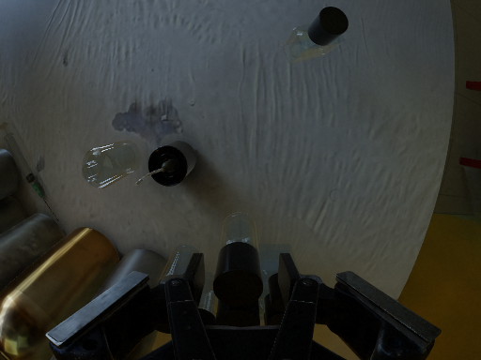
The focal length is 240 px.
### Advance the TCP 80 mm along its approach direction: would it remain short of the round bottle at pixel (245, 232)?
nope

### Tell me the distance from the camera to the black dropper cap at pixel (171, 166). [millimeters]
The range from the camera to the black dropper cap at pixel (171, 166) is 180 mm.

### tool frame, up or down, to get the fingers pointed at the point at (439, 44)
In the gripper's own frame, pointing straight at the point at (439, 44) requires the gripper to move up.

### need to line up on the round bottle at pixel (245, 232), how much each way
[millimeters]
To aim the arm at the round bottle at pixel (245, 232), jog it 3 mm right and 11 mm up.

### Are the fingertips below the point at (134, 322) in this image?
Nope.

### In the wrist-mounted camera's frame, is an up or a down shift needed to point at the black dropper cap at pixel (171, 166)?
To aim directly at the black dropper cap at pixel (171, 166), the end effector must shift, in its own camera frame, up.

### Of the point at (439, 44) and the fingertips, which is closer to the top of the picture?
The point at (439, 44) is closer to the top edge than the fingertips.

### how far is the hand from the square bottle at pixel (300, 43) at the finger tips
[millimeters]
The straight-line distance between the gripper tips and the square bottle at pixel (300, 43) is 156 mm.

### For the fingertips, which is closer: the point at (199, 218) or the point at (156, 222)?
The hand is nearer to either the point at (199, 218) or the point at (156, 222), and that one is the point at (199, 218).

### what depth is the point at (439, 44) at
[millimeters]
The distance between the lens and the point at (439, 44) is 180 mm.

